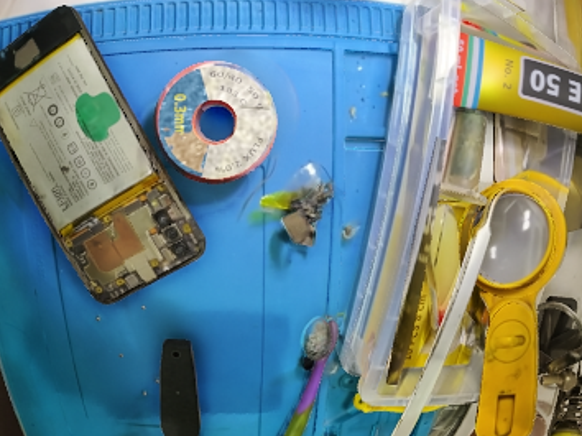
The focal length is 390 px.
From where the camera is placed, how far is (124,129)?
17.9cm

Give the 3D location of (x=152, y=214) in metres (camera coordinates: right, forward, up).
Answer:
(-0.071, 0.192, 0.002)

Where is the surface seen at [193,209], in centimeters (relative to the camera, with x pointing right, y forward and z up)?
(-5.1, 20.1, 0.4)

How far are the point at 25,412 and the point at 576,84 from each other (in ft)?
1.298

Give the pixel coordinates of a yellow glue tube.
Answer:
(512, 92)

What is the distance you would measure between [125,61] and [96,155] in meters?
0.052

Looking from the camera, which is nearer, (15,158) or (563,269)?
(15,158)

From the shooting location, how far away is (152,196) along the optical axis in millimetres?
189

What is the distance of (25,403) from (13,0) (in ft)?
0.890

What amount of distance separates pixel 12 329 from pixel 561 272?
391 millimetres

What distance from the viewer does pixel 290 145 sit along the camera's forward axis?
0.201 meters

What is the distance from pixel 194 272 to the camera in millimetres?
209

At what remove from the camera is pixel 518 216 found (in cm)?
18.5

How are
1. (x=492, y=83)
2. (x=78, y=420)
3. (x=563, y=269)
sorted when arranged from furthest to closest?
(x=563, y=269) → (x=78, y=420) → (x=492, y=83)

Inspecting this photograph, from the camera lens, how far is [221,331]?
0.218m

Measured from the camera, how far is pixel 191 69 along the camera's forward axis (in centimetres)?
16.2

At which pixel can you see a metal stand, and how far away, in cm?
(568,336), 25.5 cm

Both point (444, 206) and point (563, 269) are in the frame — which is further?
point (563, 269)

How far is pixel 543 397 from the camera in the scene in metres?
0.280
